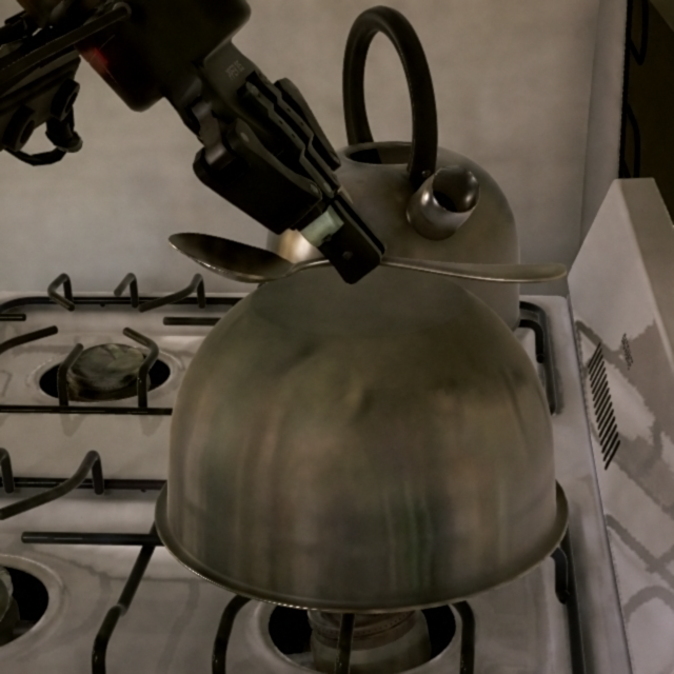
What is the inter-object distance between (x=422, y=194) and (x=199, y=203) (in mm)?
397

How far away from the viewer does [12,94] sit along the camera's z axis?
0.624m

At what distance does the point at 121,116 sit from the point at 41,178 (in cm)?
9.8

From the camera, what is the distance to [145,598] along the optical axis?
2.568 ft

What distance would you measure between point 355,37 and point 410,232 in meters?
0.169

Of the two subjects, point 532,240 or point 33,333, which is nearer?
point 33,333

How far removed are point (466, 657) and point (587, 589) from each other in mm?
126

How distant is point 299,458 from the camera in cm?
62.0

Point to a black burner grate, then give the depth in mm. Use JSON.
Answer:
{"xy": [162, 301], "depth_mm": 1094}

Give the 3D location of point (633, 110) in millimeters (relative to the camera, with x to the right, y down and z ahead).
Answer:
(364, -279, 1696)

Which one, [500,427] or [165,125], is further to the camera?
[165,125]

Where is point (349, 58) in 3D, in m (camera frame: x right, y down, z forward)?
(0.009, -0.206, 1.023)

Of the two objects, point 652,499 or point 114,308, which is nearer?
point 652,499

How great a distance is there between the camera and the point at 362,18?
98.0 cm

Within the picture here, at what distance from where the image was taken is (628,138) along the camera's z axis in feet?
5.761

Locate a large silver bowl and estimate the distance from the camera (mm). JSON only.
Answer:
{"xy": [336, 477], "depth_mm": 617}

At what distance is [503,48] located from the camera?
46.23 inches

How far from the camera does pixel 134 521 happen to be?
2.818 feet

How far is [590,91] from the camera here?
1182 mm

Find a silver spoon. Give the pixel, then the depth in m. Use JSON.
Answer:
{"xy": [258, 268], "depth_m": 0.693}
